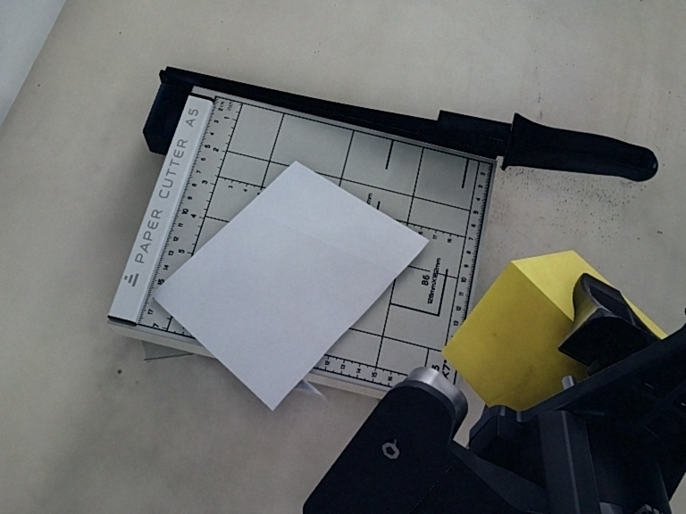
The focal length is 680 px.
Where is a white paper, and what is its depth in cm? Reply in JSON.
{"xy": [241, 297], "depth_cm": 42.5}
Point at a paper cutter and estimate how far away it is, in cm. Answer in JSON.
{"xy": [439, 195], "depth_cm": 46.3}
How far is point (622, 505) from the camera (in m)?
0.207
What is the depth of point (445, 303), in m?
0.437
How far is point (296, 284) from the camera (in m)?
0.431
